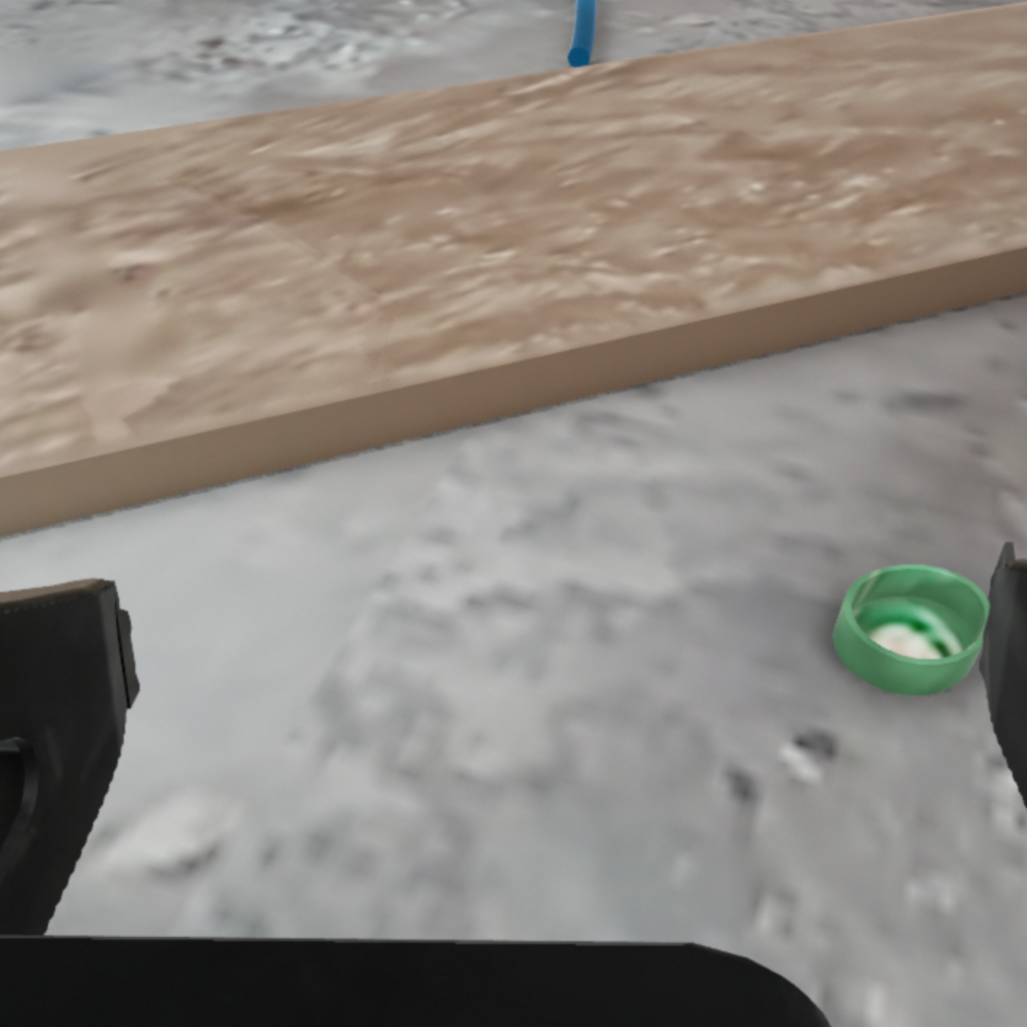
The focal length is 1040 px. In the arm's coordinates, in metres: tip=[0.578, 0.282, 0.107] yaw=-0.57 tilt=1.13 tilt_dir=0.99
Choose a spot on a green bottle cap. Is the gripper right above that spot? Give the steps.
Green bottle cap: pixel (895, 621)
Spot straight below the gripper: below the image
Offset right in the image ~ 0.078 m
Offset up in the image ~ 0.087 m
Image right, in the arm's axes = (cos(yaw), sin(yaw)) = (cos(-0.57), sin(-0.57)) = (0.842, -0.540)
Image up, in the arm's axes = (-sin(yaw), cos(yaw)) = (0.540, 0.842)
Move = offset right * image right + offset up * image up = 0.078 * (0.842, -0.540) + 0.087 * (0.540, 0.842) = (0.113, 0.031) m
Target = tip + move = (0.578, 0.282) + (0.113, 0.031) = (0.691, 0.313) m
Length of the move = sqrt(0.113**2 + 0.031**2) = 0.117 m
Lined up (within 0.02 m)? 0.117 >= 0.02, so no
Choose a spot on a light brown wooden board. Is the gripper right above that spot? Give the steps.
Light brown wooden board: pixel (966, 134)
Spot straight below the gripper: below the image
Offset right in the image ~ 0.145 m
Offset up in the image ~ 0.291 m
Image right, in the arm's axes = (cos(yaw), sin(yaw)) = (cos(-0.57), sin(-0.57)) = (0.842, -0.540)
Image up, in the arm's axes = (-sin(yaw), cos(yaw)) = (0.540, 0.842)
Move = offset right * image right + offset up * image up = 0.145 * (0.842, -0.540) + 0.291 * (0.540, 0.842) = (0.279, 0.167) m
Target = tip + move = (0.578, 0.282) + (0.279, 0.167) = (0.857, 0.449) m
Length of the move = sqrt(0.279**2 + 0.167**2) = 0.325 m
Lined up (within 0.02 m)? 0.325 >= 0.02, so no
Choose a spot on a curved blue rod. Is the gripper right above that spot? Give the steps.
Curved blue rod: pixel (585, 19)
Spot straight below the gripper: below the image
Offset right in the image ~ 0.009 m
Offset up in the image ~ 0.412 m
Image right, in the arm's axes = (cos(yaw), sin(yaw)) = (cos(-0.57), sin(-0.57)) = (0.842, -0.540)
Image up, in the arm's axes = (-sin(yaw), cos(yaw)) = (0.540, 0.842)
Move = offset right * image right + offset up * image up = 0.009 * (0.842, -0.540) + 0.412 * (0.540, 0.842) = (0.230, 0.342) m
Target = tip + move = (0.578, 0.282) + (0.230, 0.342) = (0.808, 0.624) m
Length of the move = sqrt(0.230**2 + 0.342**2) = 0.412 m
Lined up (within 0.02 m)? 0.412 >= 0.02, so no
